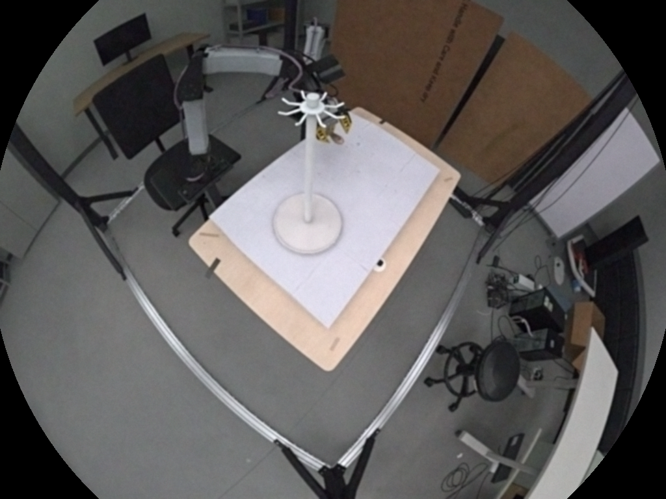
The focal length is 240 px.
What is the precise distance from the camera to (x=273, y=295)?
653 mm

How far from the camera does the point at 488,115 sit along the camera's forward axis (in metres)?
1.401

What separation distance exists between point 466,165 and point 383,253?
1.840 meters

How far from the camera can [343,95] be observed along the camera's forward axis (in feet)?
6.555

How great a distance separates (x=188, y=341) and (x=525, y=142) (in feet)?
9.359

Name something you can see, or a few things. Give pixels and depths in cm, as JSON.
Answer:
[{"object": "white utensil stand", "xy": [307, 229], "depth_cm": 70.8}]

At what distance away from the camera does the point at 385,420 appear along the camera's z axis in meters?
1.048

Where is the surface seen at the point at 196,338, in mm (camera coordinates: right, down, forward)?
(-778, 507, 1126)

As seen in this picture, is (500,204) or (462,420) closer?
(462,420)

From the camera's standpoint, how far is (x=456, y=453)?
38.39 inches

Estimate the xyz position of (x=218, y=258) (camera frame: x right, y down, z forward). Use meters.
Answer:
(-0.354, 0.027, 0.668)

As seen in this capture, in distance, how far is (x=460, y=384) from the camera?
118.1cm

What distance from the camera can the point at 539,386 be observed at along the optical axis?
3.148 feet

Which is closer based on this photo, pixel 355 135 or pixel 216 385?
pixel 355 135

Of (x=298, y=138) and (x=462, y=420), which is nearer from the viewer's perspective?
(x=462, y=420)

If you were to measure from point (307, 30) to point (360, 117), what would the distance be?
510mm

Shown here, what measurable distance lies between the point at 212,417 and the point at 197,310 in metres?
0.636

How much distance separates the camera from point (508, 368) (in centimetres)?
78.3
